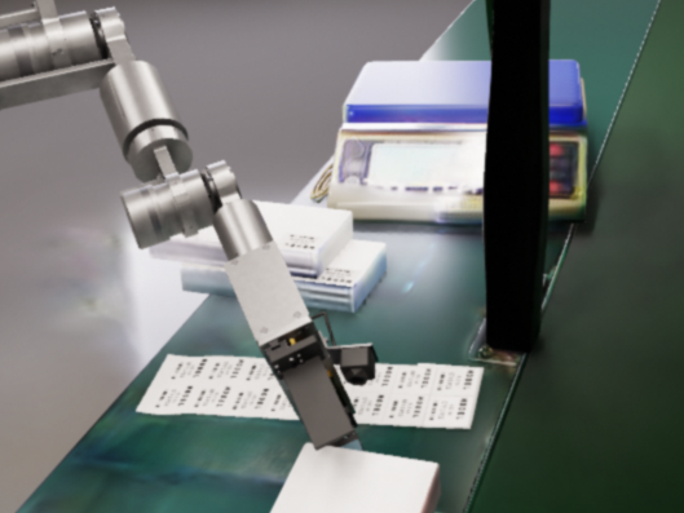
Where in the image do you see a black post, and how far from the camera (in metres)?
(507, 209), 1.056 metres

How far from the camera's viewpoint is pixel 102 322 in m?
2.768

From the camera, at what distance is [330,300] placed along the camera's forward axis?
1.217m

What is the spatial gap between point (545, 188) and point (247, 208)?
26.4 centimetres

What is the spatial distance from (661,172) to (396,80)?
356 mm

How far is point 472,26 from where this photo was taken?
7.044 feet

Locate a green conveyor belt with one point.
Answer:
(616,363)

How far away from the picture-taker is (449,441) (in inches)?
39.69

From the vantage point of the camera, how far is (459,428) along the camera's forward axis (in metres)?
1.024

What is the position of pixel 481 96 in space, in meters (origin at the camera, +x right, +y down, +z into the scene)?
(0.172, -0.198, 1.482)

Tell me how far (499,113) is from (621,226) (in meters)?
0.405

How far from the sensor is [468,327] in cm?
117.8

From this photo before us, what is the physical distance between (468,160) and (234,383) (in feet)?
1.463

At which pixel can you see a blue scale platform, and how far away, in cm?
[453,84], 153.6 cm

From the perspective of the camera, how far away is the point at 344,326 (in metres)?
1.194

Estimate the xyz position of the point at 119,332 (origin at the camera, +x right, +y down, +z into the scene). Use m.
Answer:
(-0.506, 0.173, 2.719)

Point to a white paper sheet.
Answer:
(257, 381)

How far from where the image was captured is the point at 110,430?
1.048 m

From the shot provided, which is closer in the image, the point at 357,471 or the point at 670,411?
the point at 357,471

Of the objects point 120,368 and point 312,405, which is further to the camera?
point 120,368

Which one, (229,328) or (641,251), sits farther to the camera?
(641,251)
